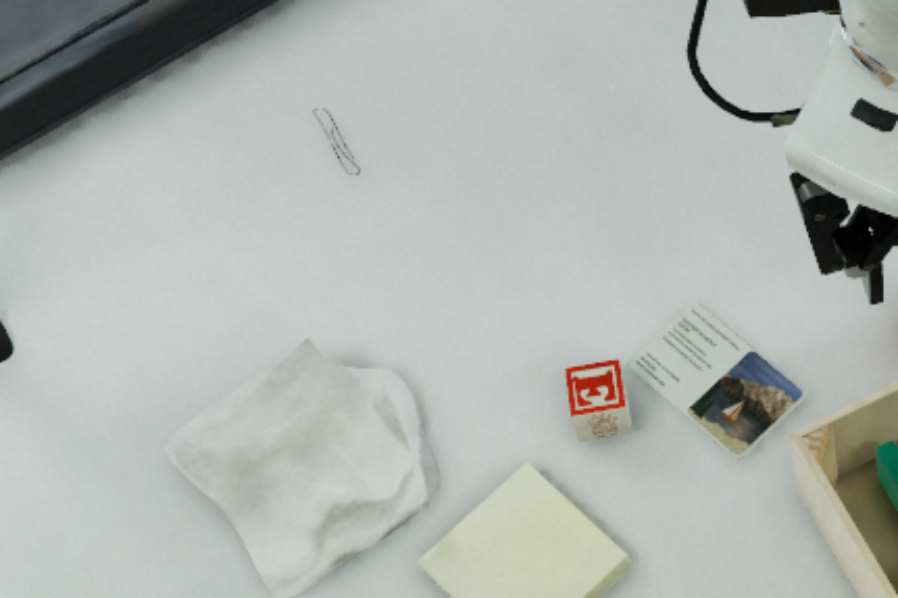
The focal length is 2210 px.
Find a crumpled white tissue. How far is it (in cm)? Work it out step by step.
Pixel: (309, 453)
Edges: (229, 520), (411, 391)
Apparent size = √((411 − 229)² + (520 − 391)²) = 223 px
True size ≈ 11.7 cm
Distance = focal length × true size ÷ apparent size = 2210 × 11.7 ÷ 223 = 116.0 cm
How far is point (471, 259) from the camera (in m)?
1.259
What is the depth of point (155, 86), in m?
1.365
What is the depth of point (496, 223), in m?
1.272
